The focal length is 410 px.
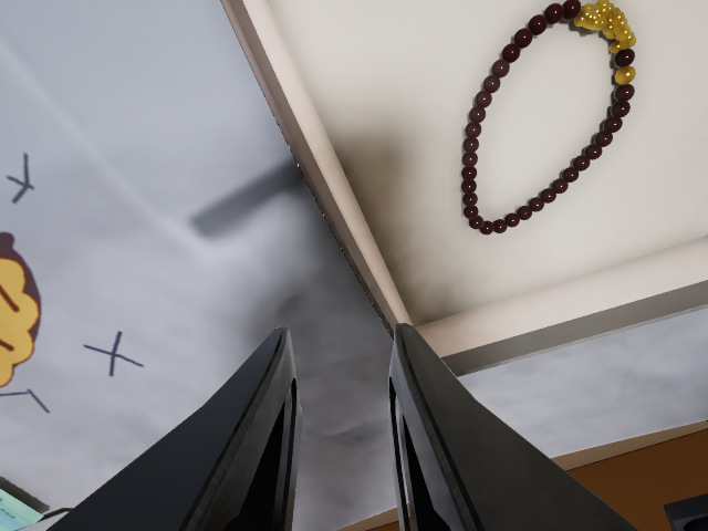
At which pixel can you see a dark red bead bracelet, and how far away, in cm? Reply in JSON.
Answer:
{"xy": [602, 12], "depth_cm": 11.8}

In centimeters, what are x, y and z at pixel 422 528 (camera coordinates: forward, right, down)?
(7.6, 1.3, 4.8)

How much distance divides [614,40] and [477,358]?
0.113 metres

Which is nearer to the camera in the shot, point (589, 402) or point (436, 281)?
point (436, 281)

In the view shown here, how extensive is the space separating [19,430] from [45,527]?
0.095 metres

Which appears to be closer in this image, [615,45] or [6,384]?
[615,45]

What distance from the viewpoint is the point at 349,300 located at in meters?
0.181

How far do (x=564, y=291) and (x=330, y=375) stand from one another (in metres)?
0.118

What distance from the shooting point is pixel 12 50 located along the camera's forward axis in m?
0.140

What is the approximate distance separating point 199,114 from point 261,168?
0.028 metres

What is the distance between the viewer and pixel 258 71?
0.105m

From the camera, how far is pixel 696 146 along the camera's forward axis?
14.2 centimetres

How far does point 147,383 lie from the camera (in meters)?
0.214

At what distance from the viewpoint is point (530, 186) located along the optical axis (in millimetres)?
150

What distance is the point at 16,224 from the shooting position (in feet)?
0.558

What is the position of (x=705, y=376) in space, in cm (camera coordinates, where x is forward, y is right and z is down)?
(21.9, 18.6, 5.9)

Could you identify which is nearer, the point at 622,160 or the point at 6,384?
the point at 622,160

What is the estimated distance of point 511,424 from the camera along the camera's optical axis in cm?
25.0
